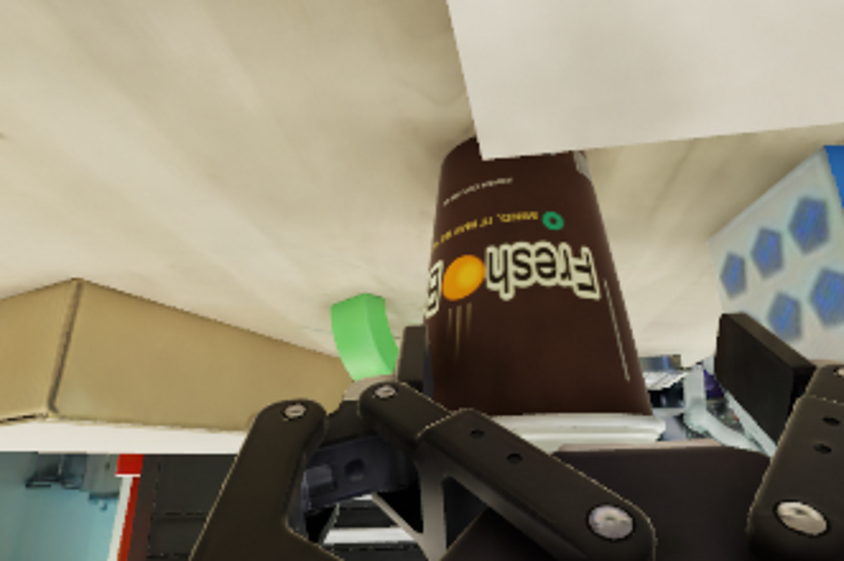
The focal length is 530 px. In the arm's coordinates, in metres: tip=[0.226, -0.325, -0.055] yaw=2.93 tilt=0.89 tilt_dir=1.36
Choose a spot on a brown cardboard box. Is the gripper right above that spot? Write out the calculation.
Brown cardboard box: pixel (14, 376)
Spot straight below the gripper: (552, 212)
Gap right in the picture ≈ -0.298 m
Gap up in the picture ≈ -0.133 m
Picture right, in the arm's axes = (cos(yaw), sin(yaw)) = (cos(2.93), sin(2.93)) = (-0.978, 0.210)
Picture up, in the arm's axes = (-sin(yaw), cos(yaw)) = (-0.210, -0.978)
Move = gap right × picture right + gap up × picture up = -0.298 × (-0.978, 0.210) + (-0.133) × (-0.210, -0.978) = (0.319, 0.067) m
New position = tip + move = (0.226, -0.325) + (0.319, 0.067) = (0.545, -0.258) m
Length of the move = √(0.319² + 0.067²) = 0.326 m
Lined up (within 0.02 m)? 0.326 ≥ 0.02, so no
